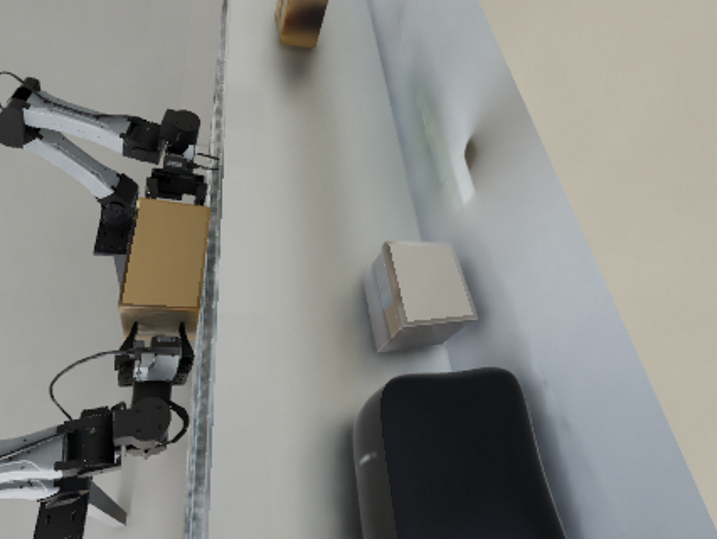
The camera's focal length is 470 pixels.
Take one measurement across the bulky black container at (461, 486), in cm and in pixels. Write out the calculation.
Real size ~ 21.9 cm
Opposite edges: (358, 498), (545, 477)
Apparent size = sqrt((545 - 358)**2 + (498 - 477)**2) = 188 px
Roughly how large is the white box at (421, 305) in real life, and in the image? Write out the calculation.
Real size ~ 17.1 cm
Opposite edges: (409, 241), (429, 344)
Apparent size = sqrt((429 - 409)**2 + (344 - 241)**2) = 105 px
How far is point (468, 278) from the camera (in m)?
0.767
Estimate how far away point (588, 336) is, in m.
0.529
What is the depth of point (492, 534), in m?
0.471
